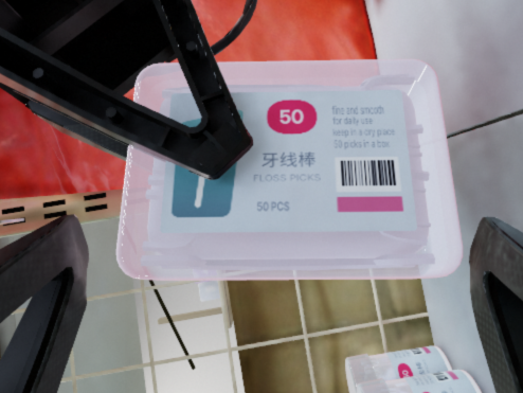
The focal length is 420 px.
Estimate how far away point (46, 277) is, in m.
0.083
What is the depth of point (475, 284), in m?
0.095
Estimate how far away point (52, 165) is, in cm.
32.1
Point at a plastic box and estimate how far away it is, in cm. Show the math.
Position in the image: (305, 173)
Edge pixels: (125, 171), (450, 169)
Apparent span = √((450 − 125)² + (171 − 169)²) = 325 px
Actual span ≈ 8.0 cm
Distance = focal length × actual span ÷ apparent span = 420 × 8.0 ÷ 325 = 10.3 cm
